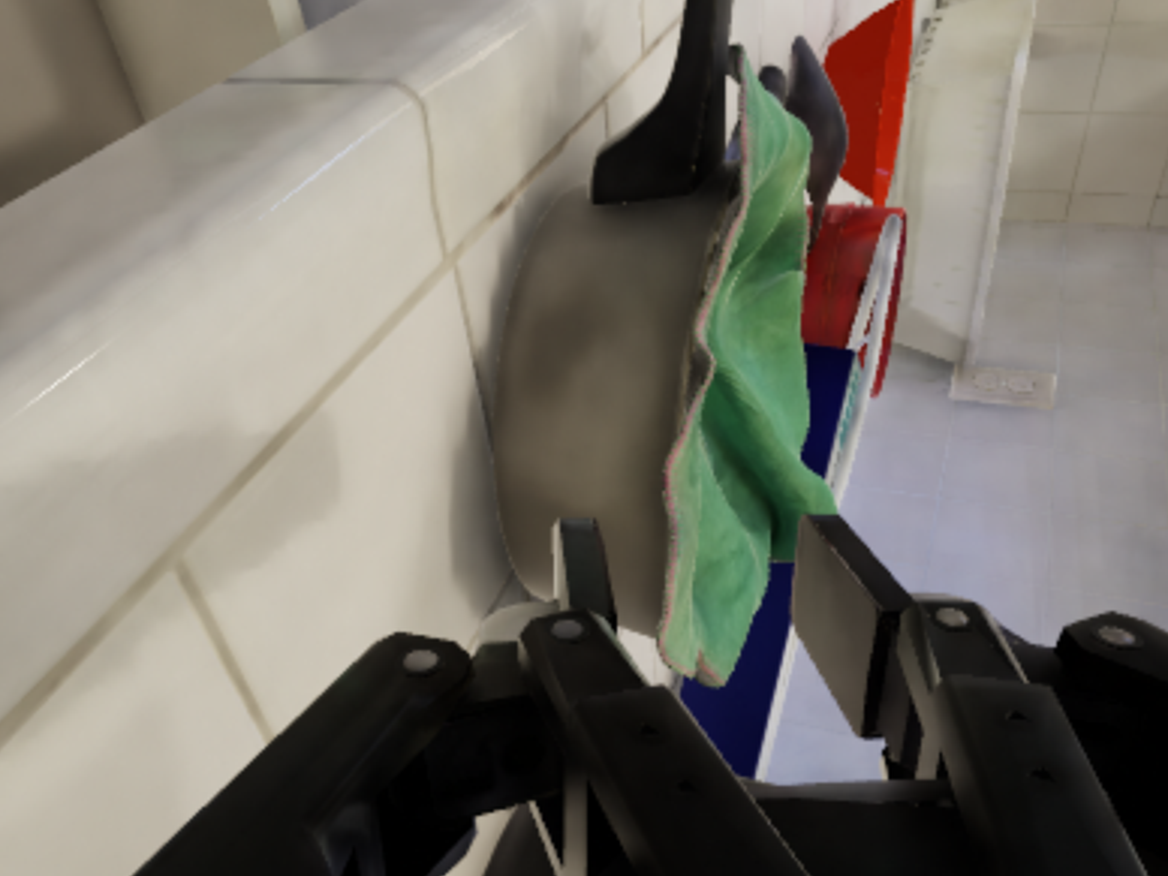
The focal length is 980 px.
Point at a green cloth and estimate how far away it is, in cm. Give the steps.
Pixel: (717, 498)
Opposite edges: (745, 640), (766, 90)
Size in pixels = sqrt((766 - 745)**2 + (640 - 90)**2) = 550 px
Physical size ~ 17.0 cm
Depth = focal length * physical size / size in pixels = 980 * 17.0 / 550 = 30.3 cm
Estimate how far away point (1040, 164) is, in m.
1.43
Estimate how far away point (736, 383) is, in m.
0.34
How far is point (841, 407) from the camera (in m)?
0.52
